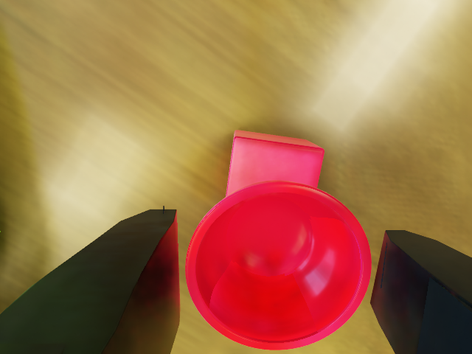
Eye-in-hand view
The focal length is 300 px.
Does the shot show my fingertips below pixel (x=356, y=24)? Yes.
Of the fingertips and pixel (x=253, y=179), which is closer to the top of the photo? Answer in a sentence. Pixel (x=253, y=179) is closer to the top edge than the fingertips.
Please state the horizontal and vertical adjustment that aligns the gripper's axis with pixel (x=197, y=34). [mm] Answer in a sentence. The gripper is lined up with pixel (x=197, y=34) once it moves 25 mm left and 68 mm up.
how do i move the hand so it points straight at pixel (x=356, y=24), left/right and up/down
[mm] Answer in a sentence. For the TCP to aim directly at pixel (x=356, y=24), the required in-plane correction is 35 mm right and 71 mm up.
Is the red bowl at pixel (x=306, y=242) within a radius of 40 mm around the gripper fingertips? yes
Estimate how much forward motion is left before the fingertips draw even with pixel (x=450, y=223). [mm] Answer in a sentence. In the pointing direction, the distance still to close between the jaws and pixel (x=450, y=223) is 52 mm.
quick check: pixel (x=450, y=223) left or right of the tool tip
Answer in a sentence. Compared with the jaws, pixel (x=450, y=223) is off to the right.
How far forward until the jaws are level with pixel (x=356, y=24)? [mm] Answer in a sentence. For the fingertips to be even with pixel (x=356, y=24), the arm must advance 53 mm.
